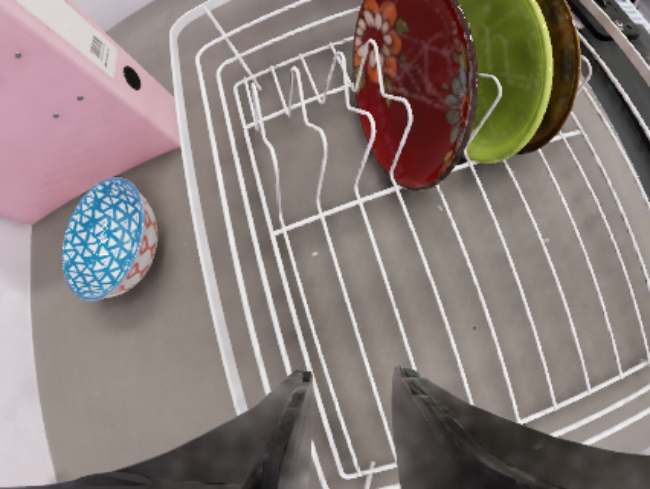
> So how far is the rice bowl at column 116, row 249 from the point at column 272, row 173? No need to be exact.
18 cm
> Need the camera-distance difference: the point at column 58, row 440 minus the white wire dish rack at column 627, row 46. No need to be exact.
16 cm
> How far is the rice bowl at column 116, row 249 from where the picture was taken? No need to be exact.
34 cm
